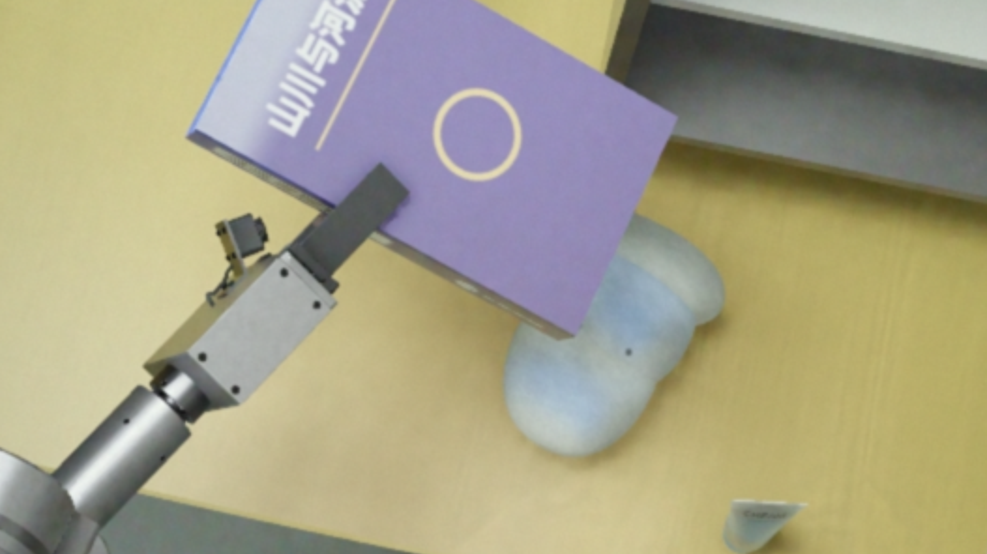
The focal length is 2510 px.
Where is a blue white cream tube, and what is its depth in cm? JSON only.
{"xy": [755, 532], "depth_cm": 181.4}
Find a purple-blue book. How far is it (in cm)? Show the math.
Pixel: (306, 68)
Endpoints: (245, 20), (627, 228)
Apparent span = √((627 − 245)² + (228 − 20)²) = 435 px
Actual span ≈ 27.0 cm
Distance = focal length × actual span / apparent span = 2510 × 27.0 / 435 = 155.8 cm
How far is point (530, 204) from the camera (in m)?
1.56
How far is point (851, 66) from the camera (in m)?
1.86
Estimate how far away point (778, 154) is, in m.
1.84
